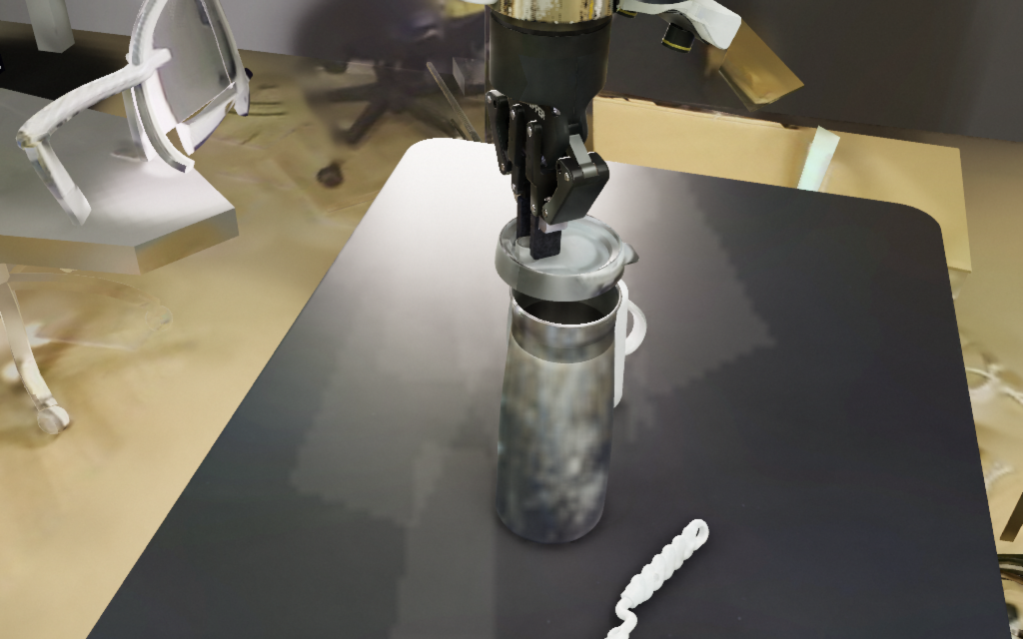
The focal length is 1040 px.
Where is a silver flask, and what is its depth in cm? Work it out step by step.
Location: (537, 496)
Opposite edges: (500, 408), (613, 416)
Size in the image = √((613 − 500)² + (416 − 408)²) = 113 px
True size ≈ 8.8 cm
Depth = focal length × true size / size in the image = 1040 × 8.8 / 113 = 81.0 cm
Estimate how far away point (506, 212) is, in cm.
127.5
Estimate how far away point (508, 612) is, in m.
0.813
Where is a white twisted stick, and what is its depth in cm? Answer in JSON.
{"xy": [639, 582], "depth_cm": 81.5}
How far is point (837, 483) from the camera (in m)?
0.933
